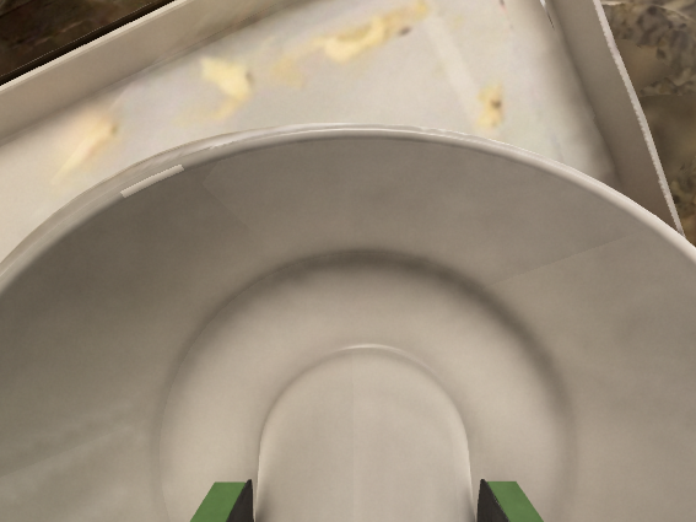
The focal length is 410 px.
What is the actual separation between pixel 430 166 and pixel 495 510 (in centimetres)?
7.2

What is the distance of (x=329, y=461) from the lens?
0.09 metres

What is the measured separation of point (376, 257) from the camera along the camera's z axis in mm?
136

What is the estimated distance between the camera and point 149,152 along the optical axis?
0.794ft

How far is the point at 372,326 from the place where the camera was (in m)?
0.14

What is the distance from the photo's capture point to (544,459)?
0.14 metres

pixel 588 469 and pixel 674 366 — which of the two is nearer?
pixel 674 366

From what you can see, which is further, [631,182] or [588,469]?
[631,182]

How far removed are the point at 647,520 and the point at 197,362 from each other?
14.1cm

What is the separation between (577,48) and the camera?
0.23 m

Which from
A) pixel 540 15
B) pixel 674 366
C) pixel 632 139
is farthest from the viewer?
pixel 540 15

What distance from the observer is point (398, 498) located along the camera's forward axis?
0.244ft

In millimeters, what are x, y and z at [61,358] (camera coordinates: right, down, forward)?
(-65, 22, 94)

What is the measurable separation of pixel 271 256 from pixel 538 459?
0.11 meters

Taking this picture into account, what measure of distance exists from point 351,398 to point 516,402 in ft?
0.21

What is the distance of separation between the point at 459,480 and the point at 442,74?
0.22 m

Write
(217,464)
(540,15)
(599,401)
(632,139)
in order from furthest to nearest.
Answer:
(540,15), (632,139), (217,464), (599,401)

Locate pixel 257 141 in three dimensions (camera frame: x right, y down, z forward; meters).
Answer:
(-0.015, -0.020, 0.071)

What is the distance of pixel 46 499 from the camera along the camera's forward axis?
0.10 m

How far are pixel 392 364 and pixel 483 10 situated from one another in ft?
0.71

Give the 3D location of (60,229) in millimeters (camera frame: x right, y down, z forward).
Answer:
(-49, -5, 72)

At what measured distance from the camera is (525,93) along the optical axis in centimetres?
23.5

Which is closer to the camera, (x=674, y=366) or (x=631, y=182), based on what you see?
(x=674, y=366)
